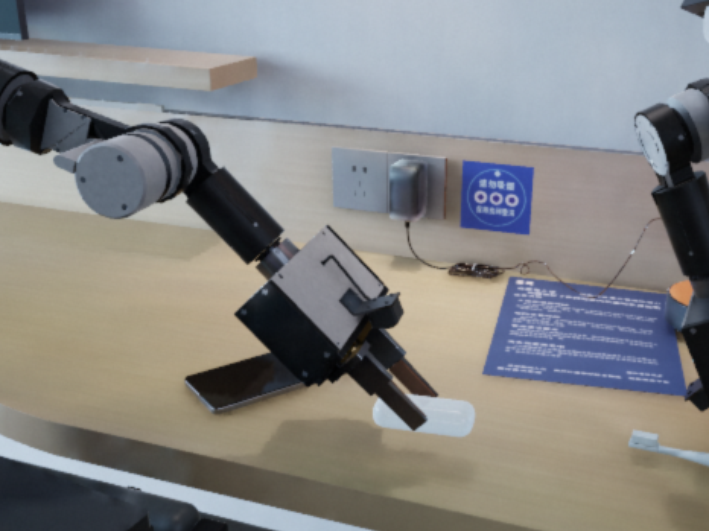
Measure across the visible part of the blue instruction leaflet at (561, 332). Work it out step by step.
True size: about 20.8 cm
Edges: (496, 325), (678, 345)
Apparent size = sqrt((678 - 496)^2 + (345 - 325)^2) = 183 px
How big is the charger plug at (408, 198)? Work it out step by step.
True size: about 9.3 cm
Edges: (408, 160), (408, 227)
Apparent size = 227 - 160 = 67 px
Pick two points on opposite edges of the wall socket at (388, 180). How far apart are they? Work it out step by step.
True size: about 8.7 cm
Edges: (385, 212), (391, 152)
Apparent size = sqrt((391 - 385)^2 + (212 - 152)^2) = 60 px
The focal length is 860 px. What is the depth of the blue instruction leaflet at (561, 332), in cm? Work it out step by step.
Distance from the camera = focal length * true size / apparent size = 860 * 20.8 / 183 = 97.7 cm
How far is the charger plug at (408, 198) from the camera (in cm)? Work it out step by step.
Distance from the camera = focal length * true size / apparent size = 860 * 9.3 / 67 = 119.4 cm
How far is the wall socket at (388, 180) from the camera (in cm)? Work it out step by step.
Distance from the camera = focal length * true size / apparent size = 860 * 8.7 / 60 = 124.7 cm
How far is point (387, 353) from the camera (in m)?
0.756
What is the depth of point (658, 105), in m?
0.654
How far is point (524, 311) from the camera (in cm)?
105.6
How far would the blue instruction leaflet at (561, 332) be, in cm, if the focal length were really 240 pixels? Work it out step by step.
Distance from the camera = focal length * true size / apparent size = 240 * 20.8 / 183 = 27.3 cm
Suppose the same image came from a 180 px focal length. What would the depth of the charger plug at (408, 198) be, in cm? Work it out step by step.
Distance from the camera = focal length * true size / apparent size = 180 * 9.3 / 67 = 25.0 cm
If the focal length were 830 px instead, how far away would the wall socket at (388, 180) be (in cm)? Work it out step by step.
Distance from the camera = focal length * true size / apparent size = 830 * 8.7 / 60 = 120.3 cm
